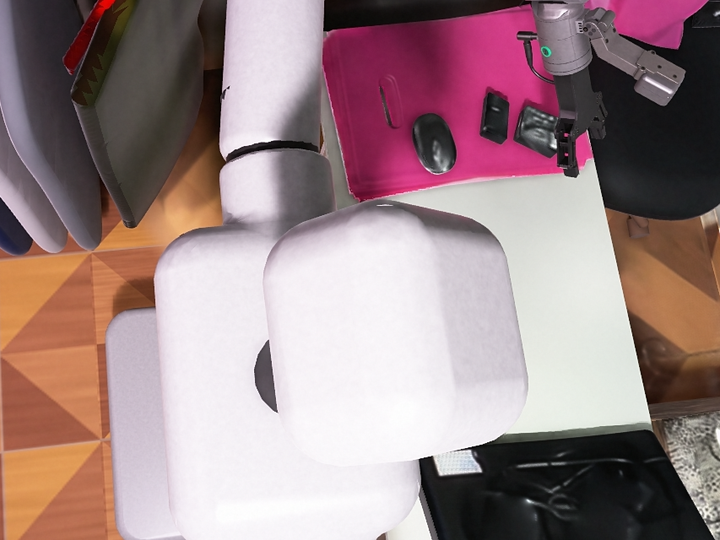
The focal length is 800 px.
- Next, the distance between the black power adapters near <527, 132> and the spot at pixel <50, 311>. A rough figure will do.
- 4 feet
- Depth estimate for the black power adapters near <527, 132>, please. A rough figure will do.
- 4 feet
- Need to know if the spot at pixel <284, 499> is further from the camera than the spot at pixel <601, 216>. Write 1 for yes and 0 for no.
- 0
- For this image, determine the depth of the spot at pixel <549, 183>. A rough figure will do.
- 4 feet
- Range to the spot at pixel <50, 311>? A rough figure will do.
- 6 feet
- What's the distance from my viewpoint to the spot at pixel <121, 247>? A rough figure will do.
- 6 feet
